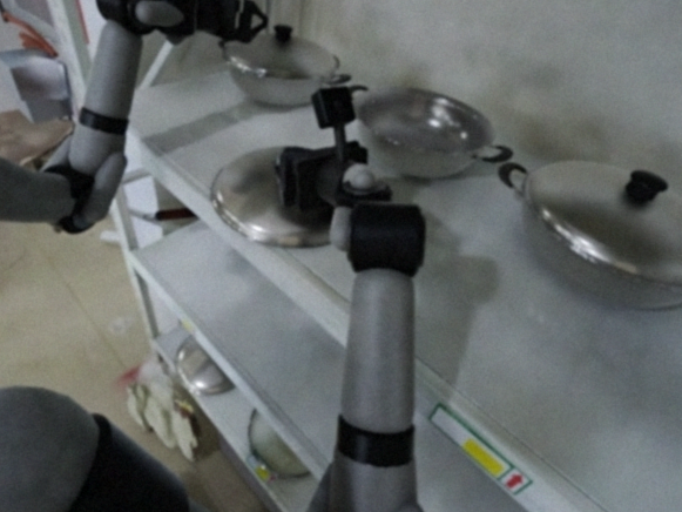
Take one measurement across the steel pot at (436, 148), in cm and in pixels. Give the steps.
Real span ≈ 24.1 cm
Opposite edges: (356, 129), (495, 135)
Apparent span = √((495 - 356)² + (135 - 129)²) = 139 px
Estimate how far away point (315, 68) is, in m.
0.790
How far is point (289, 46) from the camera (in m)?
0.805
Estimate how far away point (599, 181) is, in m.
0.519
